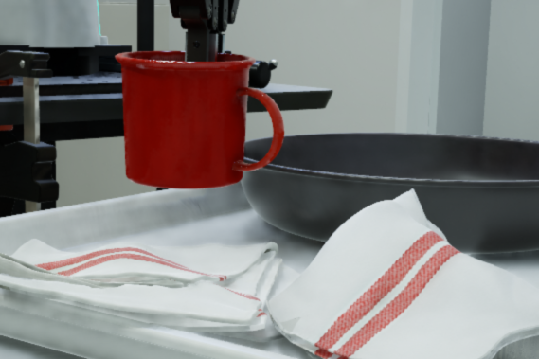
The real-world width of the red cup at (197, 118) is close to 10.1 centimeters.
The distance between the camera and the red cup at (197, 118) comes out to 68.4 centimeters.
